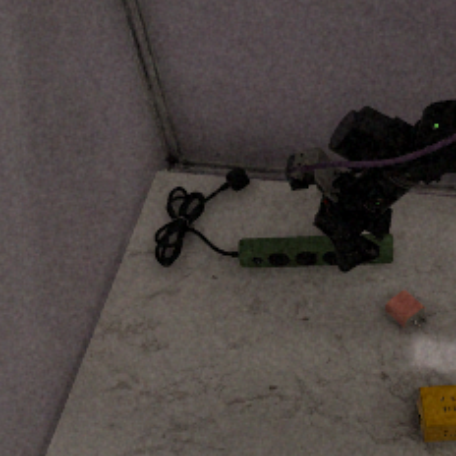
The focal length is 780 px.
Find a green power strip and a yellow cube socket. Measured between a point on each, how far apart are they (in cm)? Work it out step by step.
Green power strip: at (260, 246), depth ≈ 129.7 cm
Yellow cube socket: at (443, 409), depth ≈ 105.7 cm
Offset in the image plane ≈ 31.1 cm
Depth offset = 129.7 - 105.7 = 24.0 cm
Total distance = √(offset in the image plane² + depth offset²) = √(31.1² + 24.0²) = 39.3 cm
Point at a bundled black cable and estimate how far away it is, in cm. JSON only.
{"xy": [236, 183], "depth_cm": 141.9}
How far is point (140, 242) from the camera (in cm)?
141.5
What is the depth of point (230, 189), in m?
1.443
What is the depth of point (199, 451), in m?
1.159
